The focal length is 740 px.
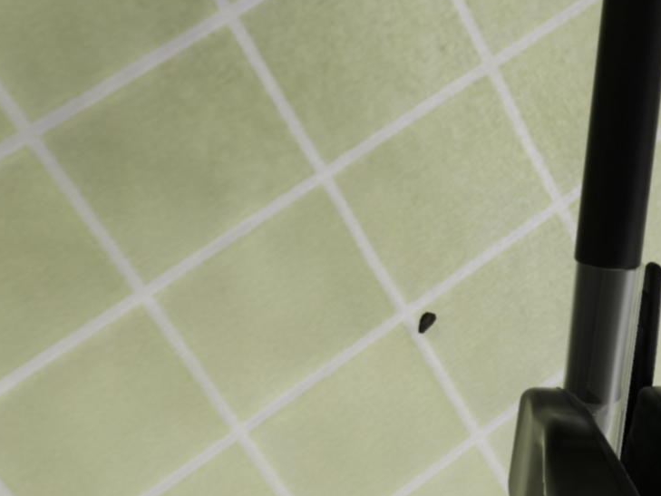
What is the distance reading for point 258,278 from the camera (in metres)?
0.164

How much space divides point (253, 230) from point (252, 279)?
11 millimetres

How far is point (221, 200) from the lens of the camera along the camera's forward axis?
15.9 centimetres

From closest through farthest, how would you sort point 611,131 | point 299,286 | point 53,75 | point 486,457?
point 611,131 → point 53,75 → point 299,286 → point 486,457

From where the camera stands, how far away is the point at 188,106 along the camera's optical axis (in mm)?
154

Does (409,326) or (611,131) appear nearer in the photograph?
(611,131)

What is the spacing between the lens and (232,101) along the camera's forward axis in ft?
0.515

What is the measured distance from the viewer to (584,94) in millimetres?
181

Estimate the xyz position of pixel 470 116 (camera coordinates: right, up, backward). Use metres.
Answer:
(0.033, 0.031, -0.174)

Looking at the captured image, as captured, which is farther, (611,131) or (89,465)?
(89,465)

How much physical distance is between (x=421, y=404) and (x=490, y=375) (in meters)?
0.019

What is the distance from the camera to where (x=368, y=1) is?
0.162 metres

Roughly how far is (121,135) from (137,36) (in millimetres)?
20

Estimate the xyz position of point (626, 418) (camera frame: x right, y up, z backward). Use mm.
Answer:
(46, -27, -117)

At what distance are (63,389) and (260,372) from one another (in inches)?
1.67

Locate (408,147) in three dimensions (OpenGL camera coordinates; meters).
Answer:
(0.018, 0.023, -0.170)

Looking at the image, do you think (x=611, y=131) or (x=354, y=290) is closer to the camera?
(x=611, y=131)

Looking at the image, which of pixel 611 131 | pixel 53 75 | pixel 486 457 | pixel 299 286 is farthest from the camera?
pixel 486 457

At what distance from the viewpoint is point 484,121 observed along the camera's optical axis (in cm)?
17.5

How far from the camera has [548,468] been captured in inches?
3.49

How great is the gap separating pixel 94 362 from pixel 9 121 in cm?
5.2

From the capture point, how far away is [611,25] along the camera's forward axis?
10.1 cm
